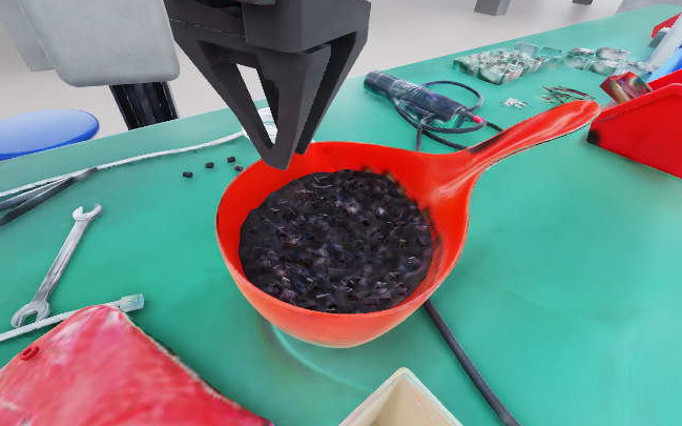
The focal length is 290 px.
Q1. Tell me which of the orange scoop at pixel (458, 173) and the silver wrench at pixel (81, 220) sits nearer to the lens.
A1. orange scoop

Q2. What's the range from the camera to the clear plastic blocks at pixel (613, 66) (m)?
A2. 0.786

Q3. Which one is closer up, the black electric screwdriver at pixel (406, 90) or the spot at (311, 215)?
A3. spot at (311, 215)

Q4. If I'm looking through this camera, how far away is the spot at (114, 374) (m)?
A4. 0.159

